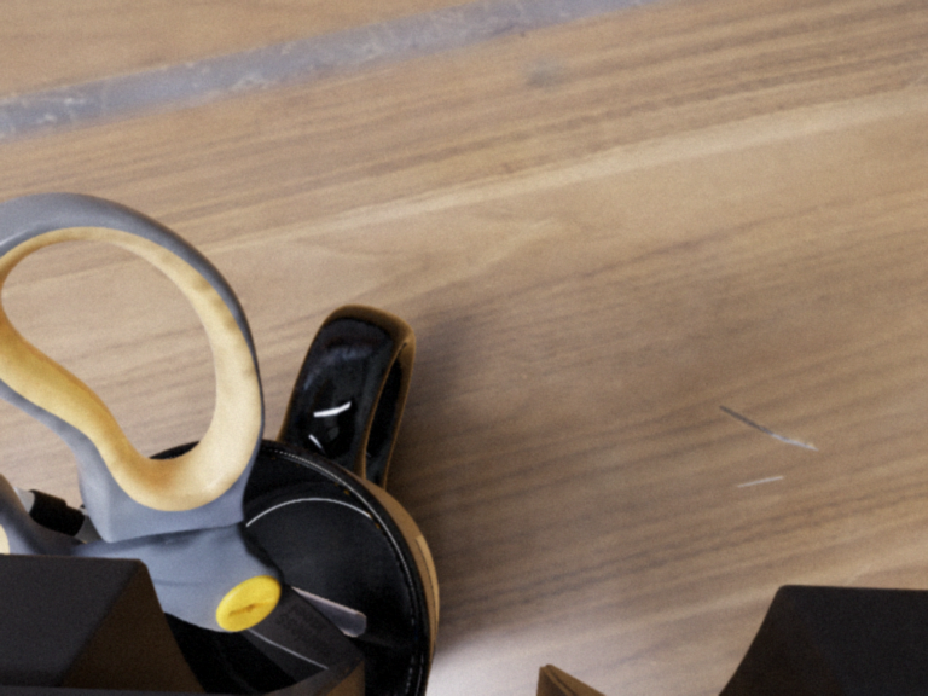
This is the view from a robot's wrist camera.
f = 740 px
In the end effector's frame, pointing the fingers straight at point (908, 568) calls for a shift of 16.5 centimeters right and 6.4 centimeters down.
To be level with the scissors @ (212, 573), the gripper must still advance 1.8 centimeters.
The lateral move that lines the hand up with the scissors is 5.4 centimeters left.
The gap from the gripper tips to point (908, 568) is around 20.5 centimeters.
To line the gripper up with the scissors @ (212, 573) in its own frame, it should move 5.4 centimeters left and 1.2 centimeters up.
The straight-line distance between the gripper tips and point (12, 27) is 32.8 centimeters.
